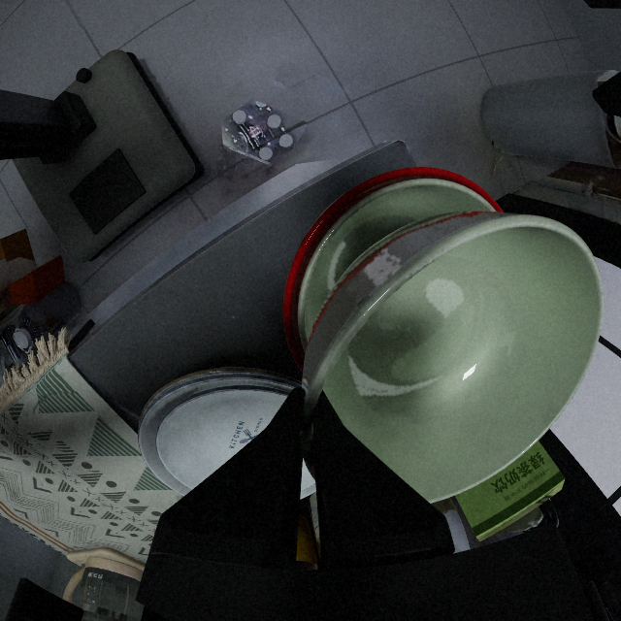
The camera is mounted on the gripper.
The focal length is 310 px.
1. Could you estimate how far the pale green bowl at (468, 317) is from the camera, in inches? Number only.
6.6
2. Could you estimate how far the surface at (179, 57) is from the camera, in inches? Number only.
27.6
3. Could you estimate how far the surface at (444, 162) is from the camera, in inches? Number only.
38.8
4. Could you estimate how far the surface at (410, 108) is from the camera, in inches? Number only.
34.8
